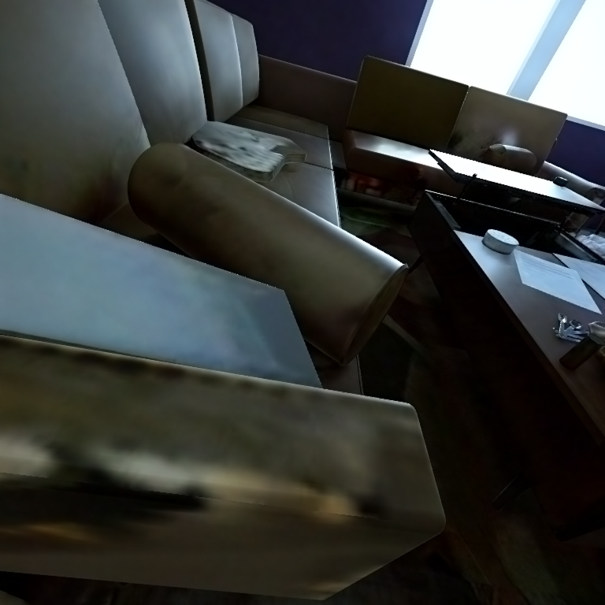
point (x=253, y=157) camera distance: 981 mm
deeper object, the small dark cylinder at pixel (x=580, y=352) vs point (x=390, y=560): the small dark cylinder at pixel (x=580, y=352)
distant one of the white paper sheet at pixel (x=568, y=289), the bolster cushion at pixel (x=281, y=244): the white paper sheet
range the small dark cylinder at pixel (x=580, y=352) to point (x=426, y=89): 1921 mm
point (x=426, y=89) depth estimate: 1882 mm
